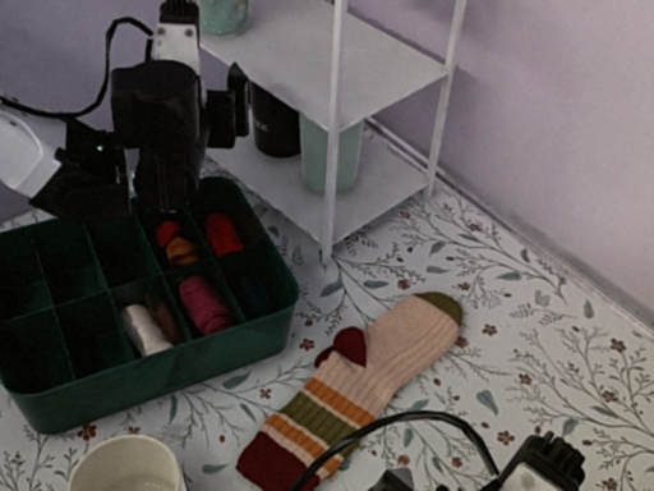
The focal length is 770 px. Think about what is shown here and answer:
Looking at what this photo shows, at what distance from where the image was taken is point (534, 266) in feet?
3.185

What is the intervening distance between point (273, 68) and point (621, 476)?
22.85 inches

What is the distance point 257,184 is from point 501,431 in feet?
1.454

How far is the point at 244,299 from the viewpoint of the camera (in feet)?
2.863

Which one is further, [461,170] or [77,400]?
[461,170]

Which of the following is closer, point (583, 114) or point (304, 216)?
point (583, 114)

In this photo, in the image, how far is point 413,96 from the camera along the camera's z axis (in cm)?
112.3

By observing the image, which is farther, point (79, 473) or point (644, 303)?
point (644, 303)

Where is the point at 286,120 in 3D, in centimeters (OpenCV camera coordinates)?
(-5.3, -16.3, 100.6)

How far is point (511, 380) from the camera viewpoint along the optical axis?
845mm

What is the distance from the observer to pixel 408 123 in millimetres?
1160

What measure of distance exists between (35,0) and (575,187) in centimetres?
69.5

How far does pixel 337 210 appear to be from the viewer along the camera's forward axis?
0.985 metres

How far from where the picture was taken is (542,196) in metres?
1.002

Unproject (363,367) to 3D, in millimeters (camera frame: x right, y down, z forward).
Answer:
(40, 132, 834)

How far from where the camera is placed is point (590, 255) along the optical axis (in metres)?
0.977

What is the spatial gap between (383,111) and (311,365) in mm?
495
